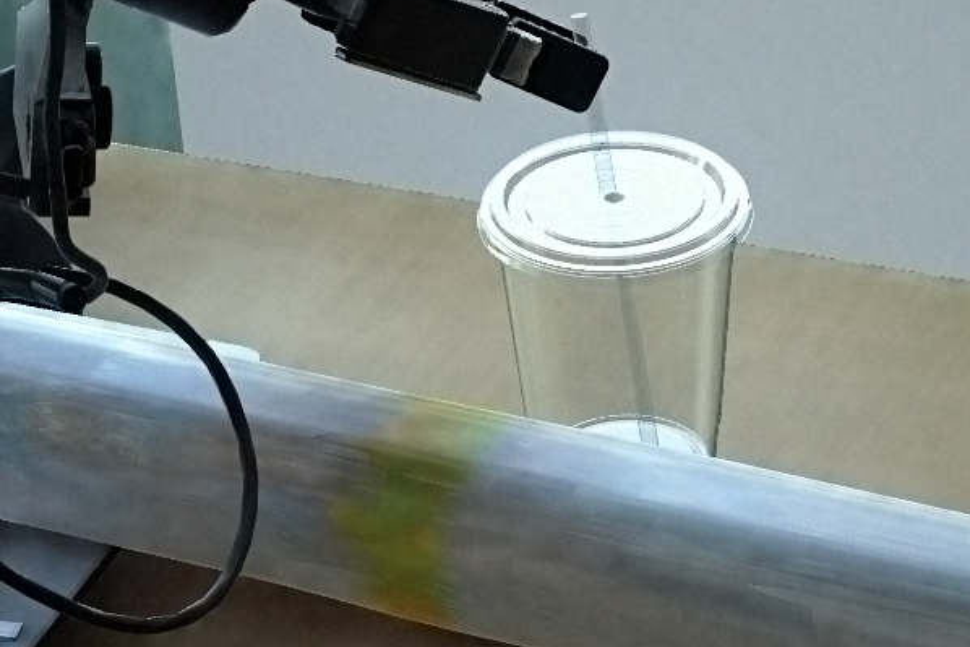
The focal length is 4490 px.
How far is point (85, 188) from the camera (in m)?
1.508
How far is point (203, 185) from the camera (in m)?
1.864
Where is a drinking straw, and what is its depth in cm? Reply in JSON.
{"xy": [604, 156], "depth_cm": 160.1}
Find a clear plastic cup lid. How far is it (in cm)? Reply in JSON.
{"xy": [709, 211], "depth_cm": 159.6}
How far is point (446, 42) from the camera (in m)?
1.530
